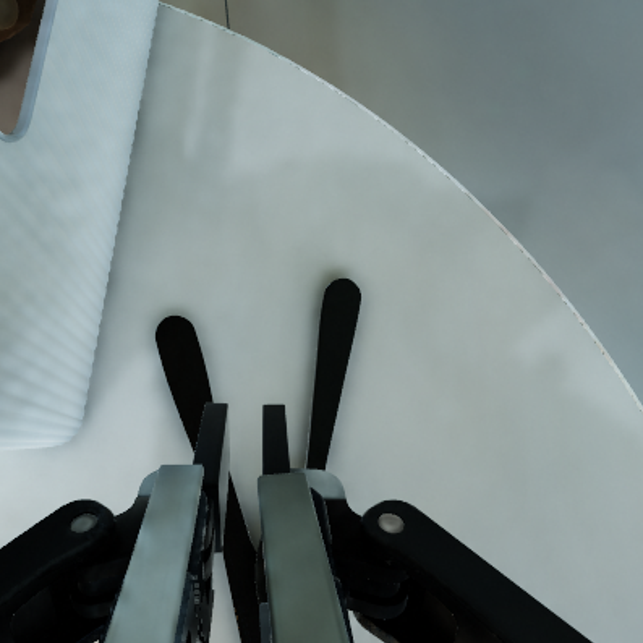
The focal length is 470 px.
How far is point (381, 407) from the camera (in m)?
0.219
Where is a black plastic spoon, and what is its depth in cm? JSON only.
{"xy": [337, 311], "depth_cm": 22.3}
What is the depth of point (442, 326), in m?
0.227
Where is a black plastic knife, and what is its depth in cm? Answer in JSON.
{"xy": [191, 404], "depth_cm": 21.5}
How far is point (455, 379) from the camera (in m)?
0.221
